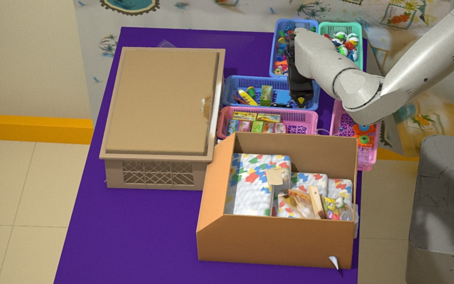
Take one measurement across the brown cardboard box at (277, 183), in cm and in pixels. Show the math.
Physical span ≈ 35.5 cm
Opposite edges: (273, 264), (280, 133)
Span in the image = √((280 - 273)² + (264 - 133)²) = 131 px
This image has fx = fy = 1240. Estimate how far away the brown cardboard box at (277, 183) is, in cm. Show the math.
Distance = focal length · physical span / span in the image = 1240 · 35.5 / 131 = 336.0 cm
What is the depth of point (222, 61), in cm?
357.8
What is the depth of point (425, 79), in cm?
298.8
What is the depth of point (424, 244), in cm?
366.0
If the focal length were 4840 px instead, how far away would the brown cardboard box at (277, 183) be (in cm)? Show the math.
Distance = focal length · physical span / span in the image = 4840 · 35.5 / 131 = 1311.6 cm
